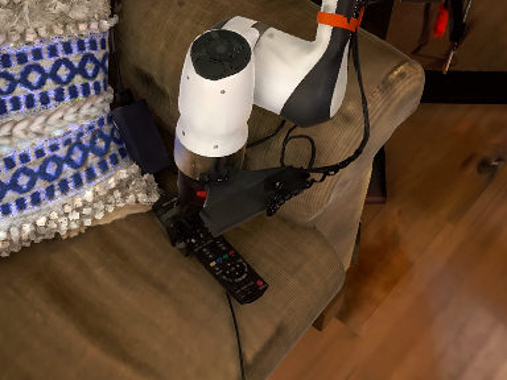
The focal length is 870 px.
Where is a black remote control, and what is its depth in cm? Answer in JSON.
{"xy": [210, 251], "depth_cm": 119.6}
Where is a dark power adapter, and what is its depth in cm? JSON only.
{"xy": [152, 151], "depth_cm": 129.3}
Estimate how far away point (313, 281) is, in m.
1.24
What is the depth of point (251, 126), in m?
1.17
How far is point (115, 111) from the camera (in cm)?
127.2
